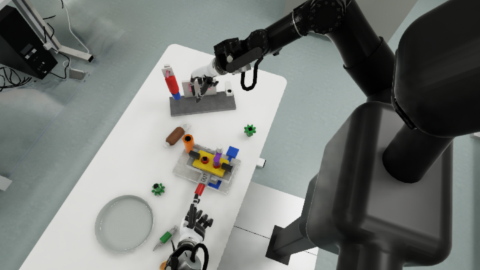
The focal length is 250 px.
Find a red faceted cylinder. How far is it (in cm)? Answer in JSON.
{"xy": [174, 84], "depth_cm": 89.8}
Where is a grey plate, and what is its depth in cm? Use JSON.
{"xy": [123, 215], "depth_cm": 83.4}
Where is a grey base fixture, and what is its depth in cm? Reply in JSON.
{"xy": [222, 183], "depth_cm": 88.5}
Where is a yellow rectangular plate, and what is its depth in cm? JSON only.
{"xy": [198, 163], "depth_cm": 80.9}
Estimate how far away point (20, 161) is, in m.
1.72
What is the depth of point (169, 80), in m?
0.88
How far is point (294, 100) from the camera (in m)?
1.97
